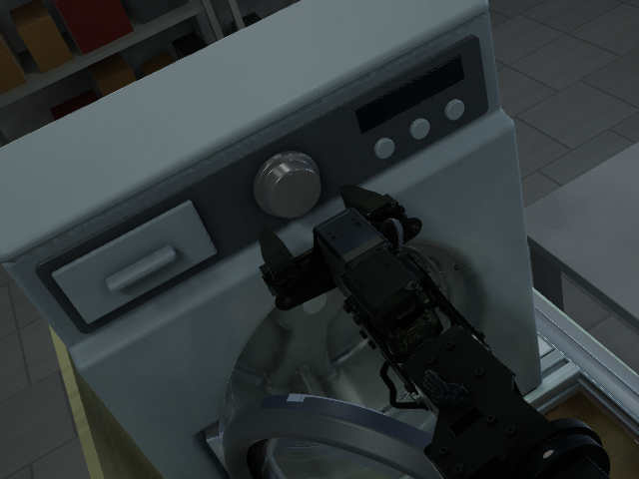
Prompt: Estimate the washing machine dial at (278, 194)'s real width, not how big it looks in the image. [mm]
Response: 46 millimetres

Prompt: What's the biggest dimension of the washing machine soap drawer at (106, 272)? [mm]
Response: 100 millimetres

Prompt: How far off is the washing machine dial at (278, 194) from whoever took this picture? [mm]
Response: 490 millimetres

